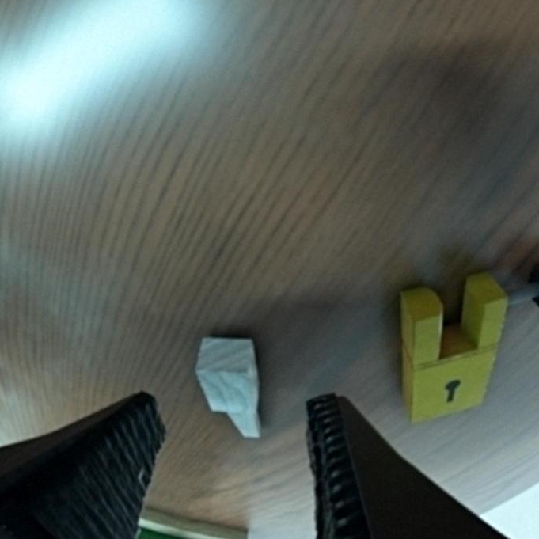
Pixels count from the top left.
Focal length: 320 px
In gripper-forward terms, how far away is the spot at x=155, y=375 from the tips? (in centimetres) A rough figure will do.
3
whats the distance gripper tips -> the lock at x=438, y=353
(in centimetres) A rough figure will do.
6
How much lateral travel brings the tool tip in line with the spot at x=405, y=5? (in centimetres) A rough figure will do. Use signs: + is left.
-4
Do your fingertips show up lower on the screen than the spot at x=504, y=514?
no
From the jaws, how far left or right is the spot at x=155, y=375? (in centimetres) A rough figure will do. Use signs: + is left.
4
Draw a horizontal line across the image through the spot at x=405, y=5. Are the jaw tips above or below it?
below
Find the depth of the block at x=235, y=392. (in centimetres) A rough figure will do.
9
